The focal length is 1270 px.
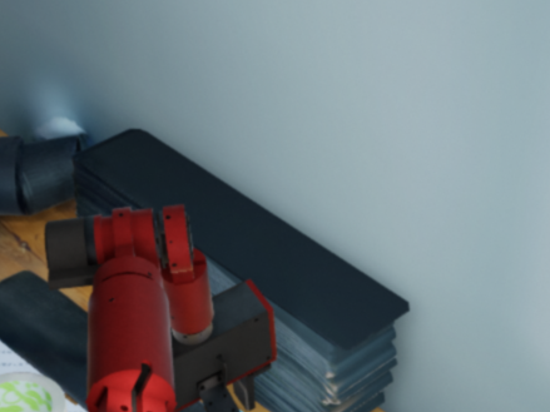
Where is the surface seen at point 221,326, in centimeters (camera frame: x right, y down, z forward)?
(-5.0, 11.1, 117.5)

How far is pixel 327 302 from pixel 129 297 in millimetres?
375

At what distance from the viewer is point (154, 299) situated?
979mm

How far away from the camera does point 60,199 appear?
1678mm

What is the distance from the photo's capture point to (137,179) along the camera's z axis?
58.15 inches

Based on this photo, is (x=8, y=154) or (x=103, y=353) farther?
(x=8, y=154)

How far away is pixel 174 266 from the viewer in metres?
1.060

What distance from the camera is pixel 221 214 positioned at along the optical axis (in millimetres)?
1424

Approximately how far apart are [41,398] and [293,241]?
1.037 ft

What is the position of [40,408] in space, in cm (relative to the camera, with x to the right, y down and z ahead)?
(-24.5, 21.2, 132.5)

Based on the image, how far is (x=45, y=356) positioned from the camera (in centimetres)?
146.7

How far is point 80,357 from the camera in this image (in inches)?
57.70

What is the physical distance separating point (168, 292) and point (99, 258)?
0.084 m

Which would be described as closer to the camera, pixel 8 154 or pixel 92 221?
pixel 92 221

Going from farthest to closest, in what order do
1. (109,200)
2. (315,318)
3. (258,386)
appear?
1. (109,200)
2. (258,386)
3. (315,318)

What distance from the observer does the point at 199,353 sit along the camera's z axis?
3.832 ft

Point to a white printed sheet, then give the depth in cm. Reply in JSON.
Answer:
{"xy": [8, 362], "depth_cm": 146.0}

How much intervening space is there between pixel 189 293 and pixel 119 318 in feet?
0.520
